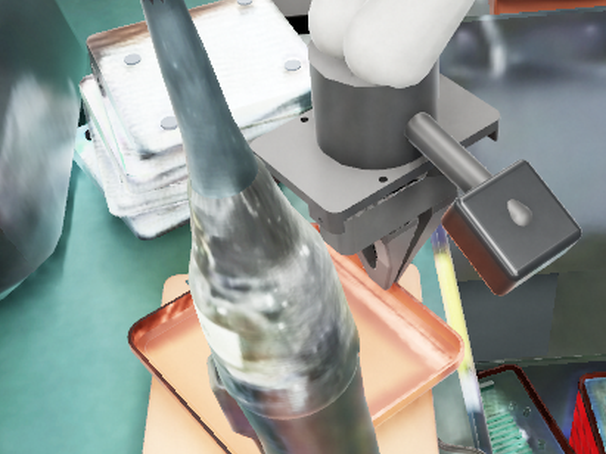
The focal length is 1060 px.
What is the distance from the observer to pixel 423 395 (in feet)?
1.726

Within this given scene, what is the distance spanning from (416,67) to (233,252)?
0.709 ft

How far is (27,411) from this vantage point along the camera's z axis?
1.827 ft

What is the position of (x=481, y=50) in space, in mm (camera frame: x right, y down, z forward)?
(184, -181, 1088)

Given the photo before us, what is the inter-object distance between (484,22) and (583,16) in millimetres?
101

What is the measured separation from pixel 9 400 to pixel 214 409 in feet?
0.400

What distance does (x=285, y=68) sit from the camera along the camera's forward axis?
2.045 ft

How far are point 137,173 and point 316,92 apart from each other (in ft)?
0.599

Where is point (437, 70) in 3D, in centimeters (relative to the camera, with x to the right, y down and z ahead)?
(5.8, -6.8, 45.6)

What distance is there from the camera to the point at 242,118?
1.987 ft

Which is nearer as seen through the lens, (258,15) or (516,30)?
(258,15)

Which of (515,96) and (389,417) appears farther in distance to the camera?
(515,96)

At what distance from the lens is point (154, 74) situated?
62.9 cm

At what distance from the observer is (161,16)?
0.642 ft

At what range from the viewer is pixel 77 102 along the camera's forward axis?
0.701 m

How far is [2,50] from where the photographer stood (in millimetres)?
602

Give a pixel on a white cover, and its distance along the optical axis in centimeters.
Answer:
(173, 218), 64.5 centimeters

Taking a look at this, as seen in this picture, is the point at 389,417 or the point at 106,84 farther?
the point at 106,84
